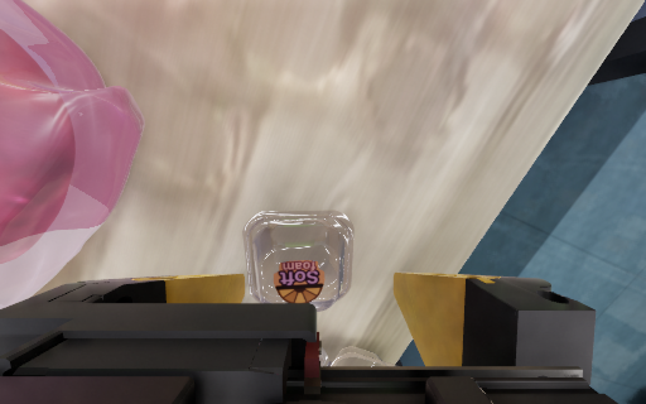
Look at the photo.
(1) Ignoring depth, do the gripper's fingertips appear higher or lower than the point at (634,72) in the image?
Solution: In the image, the gripper's fingertips appear lower than the point at (634,72).
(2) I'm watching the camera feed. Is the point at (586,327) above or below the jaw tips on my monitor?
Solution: The point at (586,327) appears below the jaw tips in the picture.
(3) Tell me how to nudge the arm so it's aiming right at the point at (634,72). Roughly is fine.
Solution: Slide 37 centimeters right and 20 centimeters up.
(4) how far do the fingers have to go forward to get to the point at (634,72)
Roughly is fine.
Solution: 12 centimeters from the fingertips.
